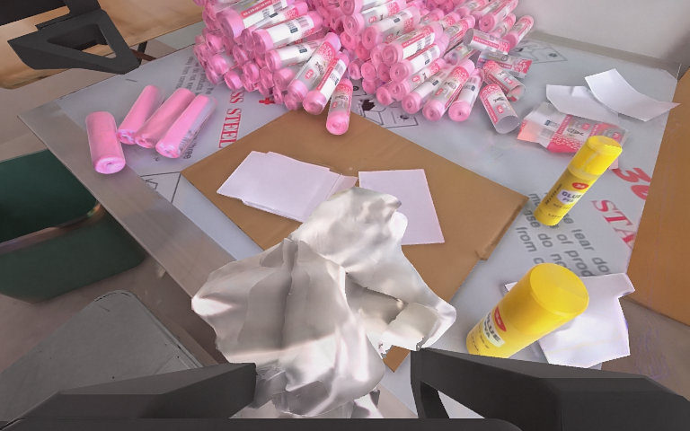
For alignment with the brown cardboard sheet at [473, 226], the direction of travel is right.
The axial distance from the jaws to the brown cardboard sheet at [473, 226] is 7.8 in.
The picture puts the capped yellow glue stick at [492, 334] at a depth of 7.8 in.
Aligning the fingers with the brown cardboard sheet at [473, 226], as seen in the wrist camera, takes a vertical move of 1.6 in up.
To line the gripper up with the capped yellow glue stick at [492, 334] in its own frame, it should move 3.9 in to the right and 0.9 in down.
